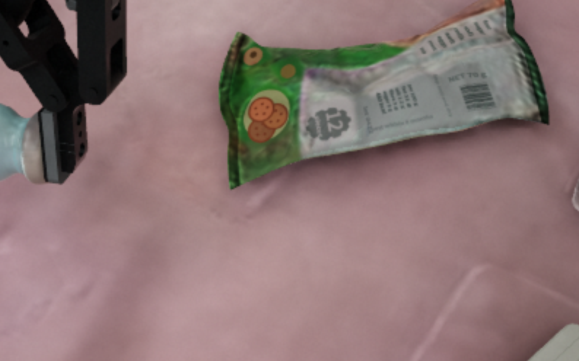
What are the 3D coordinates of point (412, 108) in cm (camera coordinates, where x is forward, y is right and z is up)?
(58.1, 7.0, 4.1)

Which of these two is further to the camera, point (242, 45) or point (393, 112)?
point (242, 45)

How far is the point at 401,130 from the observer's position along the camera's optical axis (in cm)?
57.9

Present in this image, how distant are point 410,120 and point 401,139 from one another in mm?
12

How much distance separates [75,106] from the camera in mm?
451

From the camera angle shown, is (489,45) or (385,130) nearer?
(385,130)

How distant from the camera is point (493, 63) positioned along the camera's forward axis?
0.606 m

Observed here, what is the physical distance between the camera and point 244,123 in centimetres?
59.9

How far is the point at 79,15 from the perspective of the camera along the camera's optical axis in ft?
1.387

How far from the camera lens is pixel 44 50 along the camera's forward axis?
0.442 metres

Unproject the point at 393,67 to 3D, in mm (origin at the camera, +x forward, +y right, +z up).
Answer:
(601, 61, 67)

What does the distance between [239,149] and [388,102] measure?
8.9 cm

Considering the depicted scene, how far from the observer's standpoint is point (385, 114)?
57.9cm

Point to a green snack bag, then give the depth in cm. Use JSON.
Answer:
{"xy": [344, 105], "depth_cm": 58.2}

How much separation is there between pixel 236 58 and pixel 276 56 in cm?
2.4

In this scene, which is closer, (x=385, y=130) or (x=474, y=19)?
(x=385, y=130)

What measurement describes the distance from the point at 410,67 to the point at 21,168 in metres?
0.237

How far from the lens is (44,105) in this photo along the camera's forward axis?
448 mm
